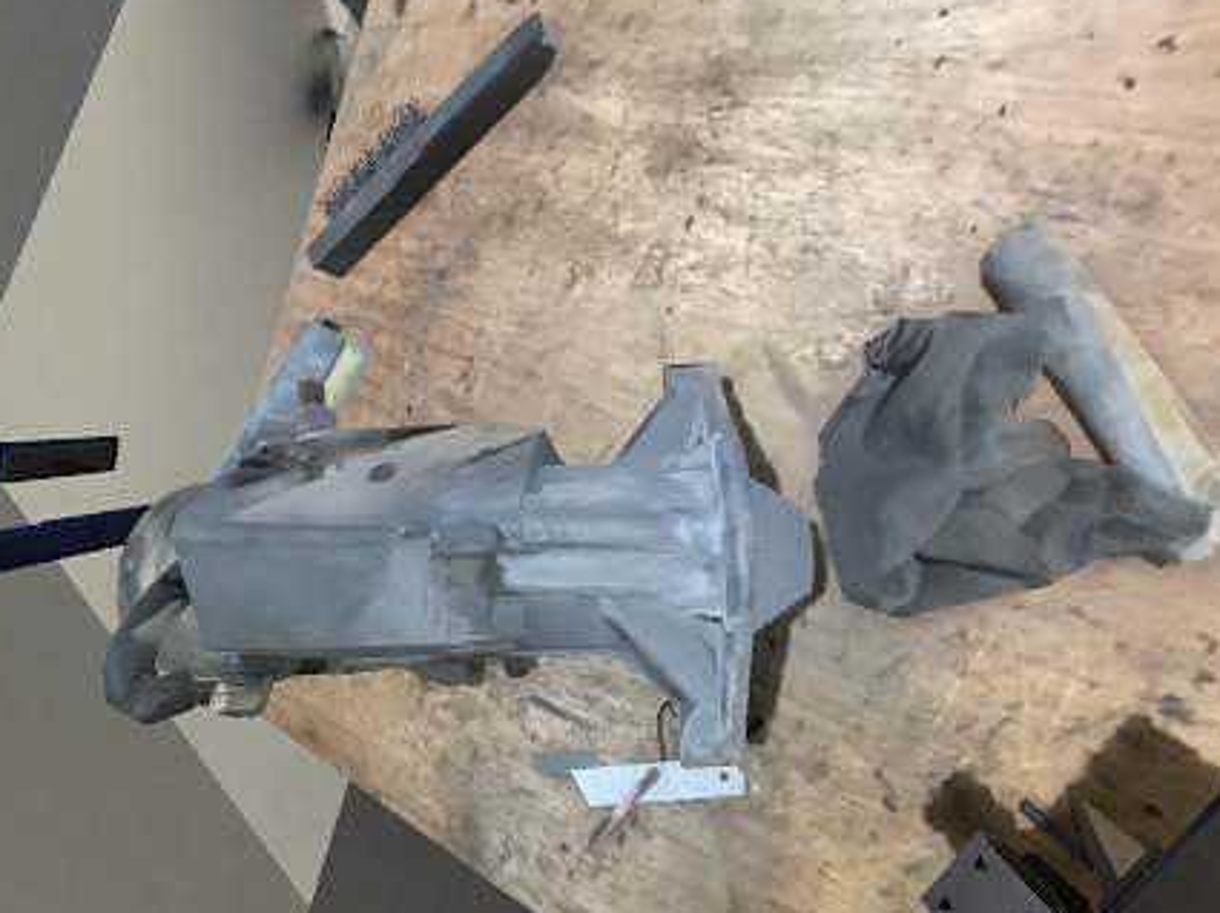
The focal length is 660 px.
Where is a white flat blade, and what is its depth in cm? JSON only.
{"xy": [618, 788], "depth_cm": 34.6}
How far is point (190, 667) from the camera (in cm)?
30.2
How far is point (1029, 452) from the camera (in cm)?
27.1
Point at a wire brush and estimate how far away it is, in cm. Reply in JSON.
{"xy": [406, 179], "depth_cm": 42.3}
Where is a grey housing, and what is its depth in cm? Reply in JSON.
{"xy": [366, 512], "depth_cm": 21.9}
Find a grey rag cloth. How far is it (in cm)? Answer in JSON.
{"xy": [1000, 523], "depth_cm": 26.7}
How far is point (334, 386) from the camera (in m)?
0.45
